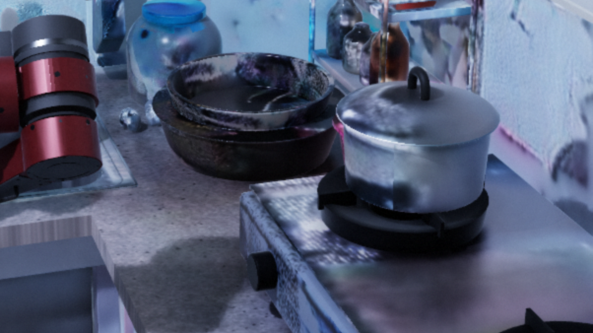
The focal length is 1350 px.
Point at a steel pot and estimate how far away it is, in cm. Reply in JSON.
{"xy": [415, 138], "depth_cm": 150.8}
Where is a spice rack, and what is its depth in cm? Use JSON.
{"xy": [446, 2], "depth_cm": 202.5}
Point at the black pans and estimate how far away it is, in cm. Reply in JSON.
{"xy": [279, 139], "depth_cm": 193.7}
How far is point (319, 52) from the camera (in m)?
2.26
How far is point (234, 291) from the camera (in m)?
1.68
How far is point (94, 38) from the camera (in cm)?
230.7
